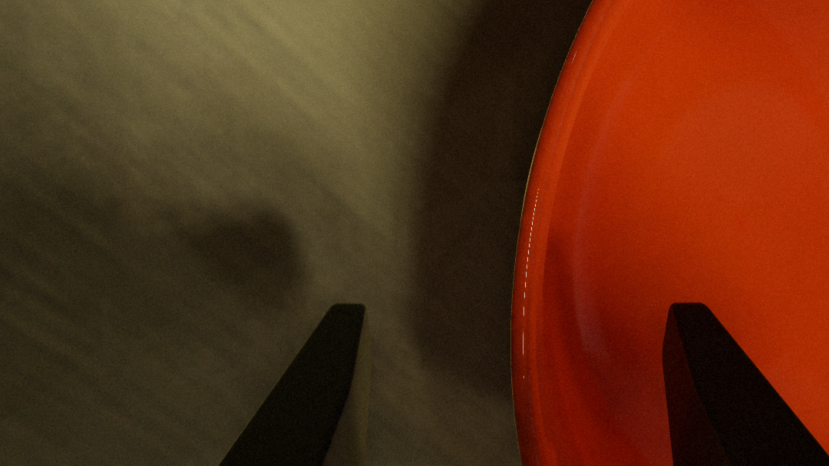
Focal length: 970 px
Operator: In order to align with the spot at pixel <269, 3>, should the arm translate left or right?
Robot: Left.
Operator: The spot at pixel <496, 30> sideways from the fingers: how far? Report lengths in metres.
Robot: 0.002 m to the left.
Operator: How far forward until the jaws are level with the spot at pixel <496, 30>? Report lengths in metres.
Robot: 0.057 m.
Operator: How far must you still advance to be level with the spot at pixel <269, 3>? Report lengths in metres.
Robot: 0.043 m.
